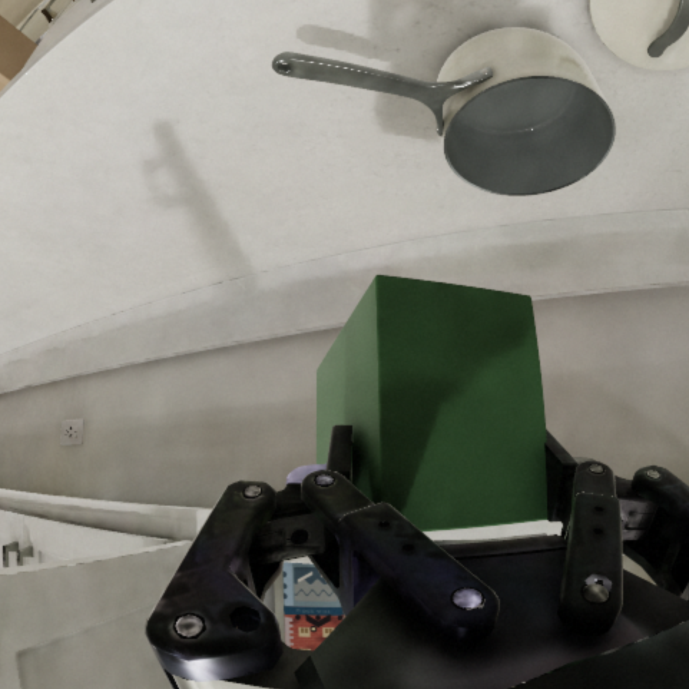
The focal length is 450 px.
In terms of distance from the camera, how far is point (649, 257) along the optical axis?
2.193 feet

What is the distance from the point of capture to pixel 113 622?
1.028 ft

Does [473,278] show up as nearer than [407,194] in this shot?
No

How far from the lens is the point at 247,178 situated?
0.67 metres

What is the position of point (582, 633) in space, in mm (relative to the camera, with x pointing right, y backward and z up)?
(42, -60, -50)

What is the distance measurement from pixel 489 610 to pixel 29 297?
1.26 meters

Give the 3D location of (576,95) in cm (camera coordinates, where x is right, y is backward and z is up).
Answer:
(29.3, -46.8, 32.8)

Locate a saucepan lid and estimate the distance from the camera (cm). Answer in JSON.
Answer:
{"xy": [641, 15], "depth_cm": 32.4}

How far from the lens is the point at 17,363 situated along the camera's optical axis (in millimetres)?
1301

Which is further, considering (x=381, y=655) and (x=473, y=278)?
(x=473, y=278)

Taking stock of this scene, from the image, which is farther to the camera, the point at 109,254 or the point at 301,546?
the point at 109,254

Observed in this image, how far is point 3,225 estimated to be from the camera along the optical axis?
0.68 metres

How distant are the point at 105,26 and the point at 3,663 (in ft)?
1.94

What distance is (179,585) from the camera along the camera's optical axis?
0.07 metres

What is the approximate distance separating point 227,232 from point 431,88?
1.711ft

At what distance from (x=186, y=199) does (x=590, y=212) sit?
2.338ft

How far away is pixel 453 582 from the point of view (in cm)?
7.1

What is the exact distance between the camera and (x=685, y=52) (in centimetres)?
34.9
